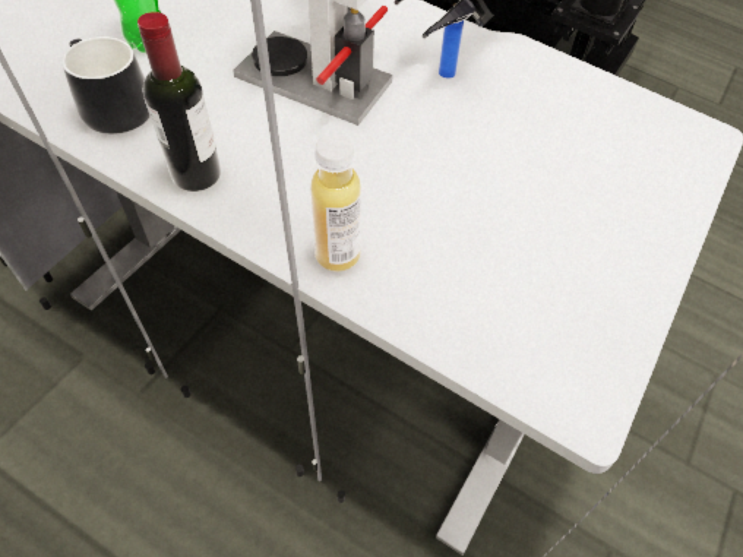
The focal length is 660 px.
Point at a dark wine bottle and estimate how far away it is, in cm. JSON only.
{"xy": [193, 127], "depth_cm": 75.2}
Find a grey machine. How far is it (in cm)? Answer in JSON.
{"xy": [351, 91], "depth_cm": 93.9}
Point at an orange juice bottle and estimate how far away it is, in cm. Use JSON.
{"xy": [342, 246], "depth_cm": 74.1}
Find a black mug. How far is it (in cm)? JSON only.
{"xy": [107, 72], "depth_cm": 89.8}
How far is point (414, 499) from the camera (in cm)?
134.3
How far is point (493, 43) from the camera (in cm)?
109.8
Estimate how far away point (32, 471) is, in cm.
129.2
